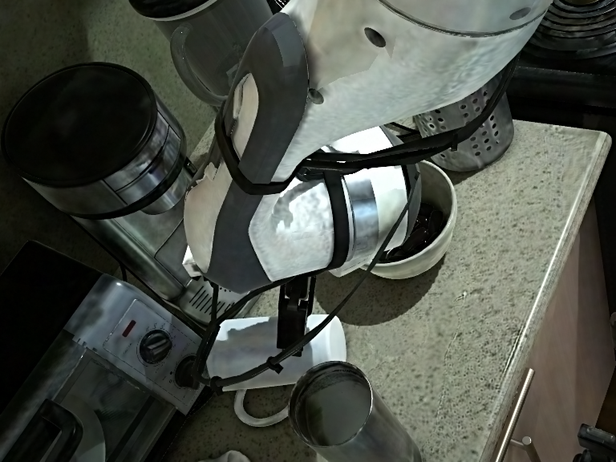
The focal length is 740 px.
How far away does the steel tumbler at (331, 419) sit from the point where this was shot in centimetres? 73.7
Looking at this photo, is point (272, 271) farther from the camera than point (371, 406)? No
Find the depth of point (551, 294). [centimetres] 84.7
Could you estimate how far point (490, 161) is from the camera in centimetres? 95.6
